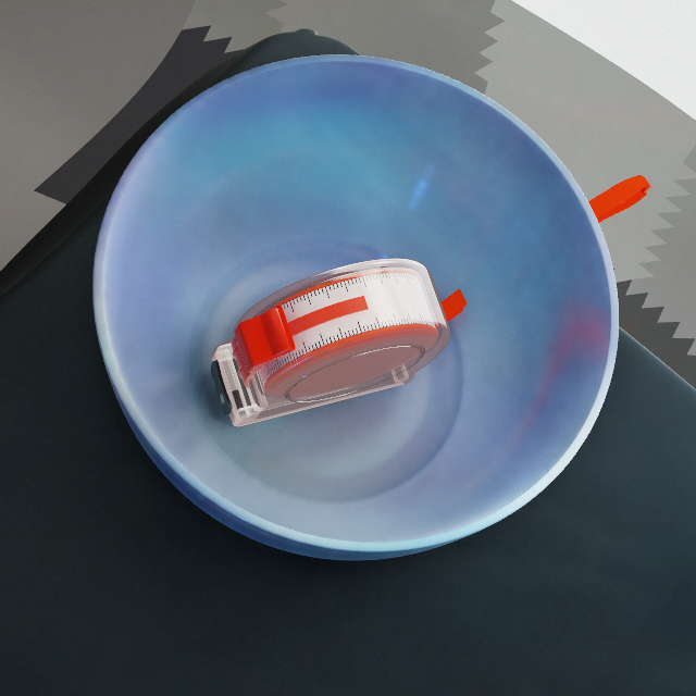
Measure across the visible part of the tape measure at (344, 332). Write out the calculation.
True size ≈ 8.4 cm
Endpoints: (210, 367), (466, 301)
Size in the image = sqrt((466 - 210)^2 + (367 - 301)^2) = 264 px
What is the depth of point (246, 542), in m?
0.67
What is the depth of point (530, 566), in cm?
68.3
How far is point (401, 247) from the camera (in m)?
0.70
